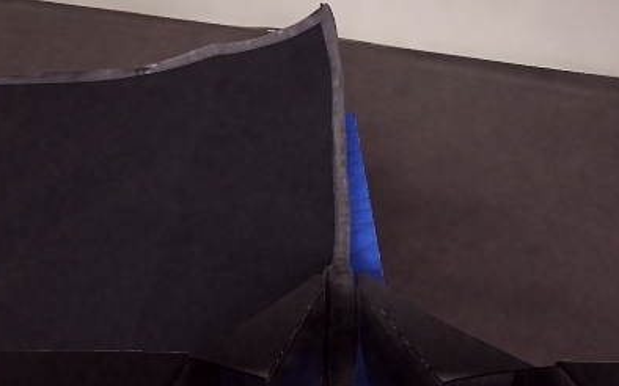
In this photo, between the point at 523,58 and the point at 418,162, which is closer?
the point at 418,162

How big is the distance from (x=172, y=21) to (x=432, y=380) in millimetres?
518

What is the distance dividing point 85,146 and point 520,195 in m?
0.276

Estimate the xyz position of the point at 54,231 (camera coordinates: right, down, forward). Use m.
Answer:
(-0.089, 0.014, 0.123)

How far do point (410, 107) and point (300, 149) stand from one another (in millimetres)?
210

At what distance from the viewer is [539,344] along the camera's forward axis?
0.600 feet

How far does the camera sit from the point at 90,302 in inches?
3.95

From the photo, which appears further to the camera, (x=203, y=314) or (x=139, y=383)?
(x=203, y=314)

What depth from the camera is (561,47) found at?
0.316 metres

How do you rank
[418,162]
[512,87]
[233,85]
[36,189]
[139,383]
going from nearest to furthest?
[139,383]
[36,189]
[233,85]
[418,162]
[512,87]

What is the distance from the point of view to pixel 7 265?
0.120m

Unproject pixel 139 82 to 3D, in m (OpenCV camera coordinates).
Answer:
(-0.083, -0.054, 0.175)

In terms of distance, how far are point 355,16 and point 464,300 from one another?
12.44 inches

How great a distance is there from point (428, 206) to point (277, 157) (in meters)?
0.154

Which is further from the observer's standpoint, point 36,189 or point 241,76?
point 241,76

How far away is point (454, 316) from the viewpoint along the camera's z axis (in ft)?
0.652

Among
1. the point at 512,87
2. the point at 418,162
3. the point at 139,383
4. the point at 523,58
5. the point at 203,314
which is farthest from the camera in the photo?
the point at 523,58

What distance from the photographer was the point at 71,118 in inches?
6.61

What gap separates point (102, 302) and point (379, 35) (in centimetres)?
37.6

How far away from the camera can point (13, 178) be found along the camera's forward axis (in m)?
0.148

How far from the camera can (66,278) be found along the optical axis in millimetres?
107

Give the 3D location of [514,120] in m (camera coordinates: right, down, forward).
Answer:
(0.186, -0.065, 0.290)

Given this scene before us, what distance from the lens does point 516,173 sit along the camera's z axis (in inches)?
10.09
